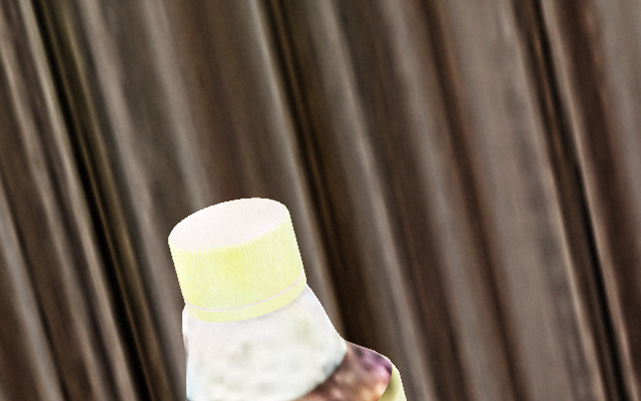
1. Where along the depth axis is point column 399, row 45, counting from the camera? Use centimeters. No need to be exact.
107 cm
2. Quick one: depth of point column 323, row 299? Use centimeters. No need to be exact.
112 cm
3. I want to know how far point column 43, row 237 is from the camera. Use centimeters. No need to be exact.
114 cm
4. Find the distance between point column 69, row 360 and the camera. Use centimeters. No need to be exact.
116 cm
5. Let me know the depth of point column 592, row 85. Use centimeters. No need to be exact.
106 cm
6. How much is the distance from point column 592, row 85 to point column 323, row 299? Use centimeters. No need to be exact.
17 cm
7. What distance is there between point column 69, row 360 and point column 358, row 83? Use centimeters. No need to be exact.
21 cm
